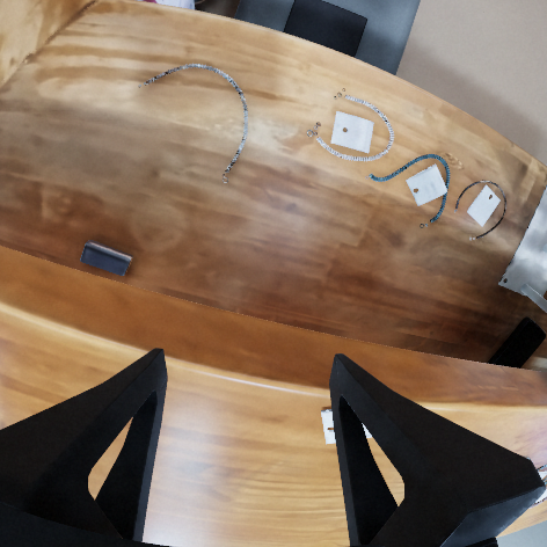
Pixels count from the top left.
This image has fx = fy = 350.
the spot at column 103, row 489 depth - 0.079 m
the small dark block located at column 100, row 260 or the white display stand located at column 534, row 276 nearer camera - the small dark block
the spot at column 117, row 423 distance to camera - 0.070 m
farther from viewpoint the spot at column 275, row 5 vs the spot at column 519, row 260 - the spot at column 275, row 5
